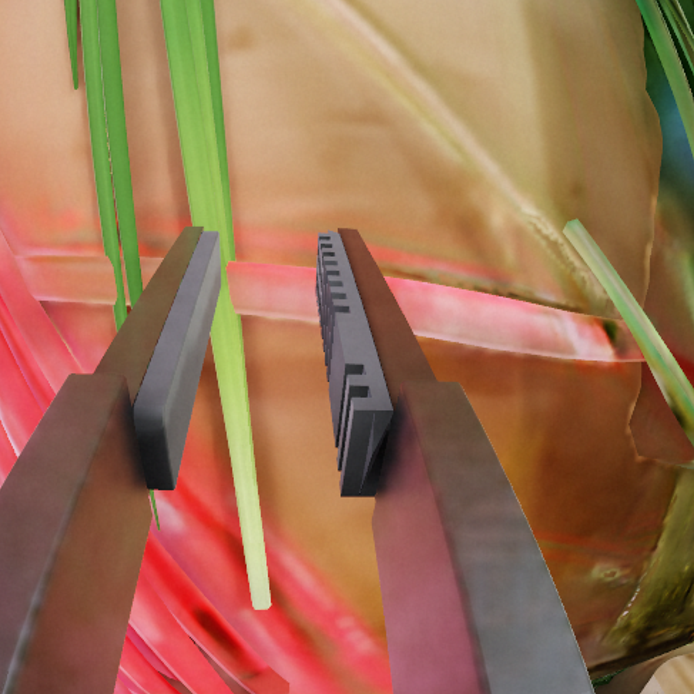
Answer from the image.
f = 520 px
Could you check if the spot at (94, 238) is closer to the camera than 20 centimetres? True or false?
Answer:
True.
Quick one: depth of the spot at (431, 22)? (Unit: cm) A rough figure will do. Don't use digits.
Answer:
Eleven centimetres.
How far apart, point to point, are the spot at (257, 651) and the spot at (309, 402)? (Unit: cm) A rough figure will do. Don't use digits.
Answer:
Nine centimetres.
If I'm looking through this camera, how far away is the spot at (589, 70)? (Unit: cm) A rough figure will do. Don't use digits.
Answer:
Twelve centimetres.
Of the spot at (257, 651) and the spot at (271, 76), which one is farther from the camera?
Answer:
The spot at (257, 651).
